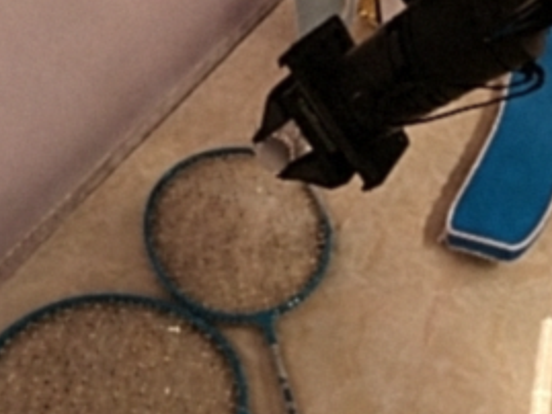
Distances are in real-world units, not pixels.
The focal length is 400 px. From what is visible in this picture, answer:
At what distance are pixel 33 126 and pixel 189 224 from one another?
18.9 cm

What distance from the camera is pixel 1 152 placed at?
1.438ft

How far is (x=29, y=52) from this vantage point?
1.461 ft

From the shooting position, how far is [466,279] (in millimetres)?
405

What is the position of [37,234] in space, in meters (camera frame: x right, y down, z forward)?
(-0.272, 0.048, 0.485)

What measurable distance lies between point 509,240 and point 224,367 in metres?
0.306

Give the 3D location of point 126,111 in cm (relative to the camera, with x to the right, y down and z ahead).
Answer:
(-19.4, -10.7, 58.7)

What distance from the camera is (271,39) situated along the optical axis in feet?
2.350

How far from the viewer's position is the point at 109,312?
0.386m

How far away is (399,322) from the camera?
372 mm

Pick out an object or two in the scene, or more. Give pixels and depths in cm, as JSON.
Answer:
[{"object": "light blue mug", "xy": [323, 1], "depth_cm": 63.5}]

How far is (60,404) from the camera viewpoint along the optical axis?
32.0 cm

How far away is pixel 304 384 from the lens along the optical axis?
0.332 metres
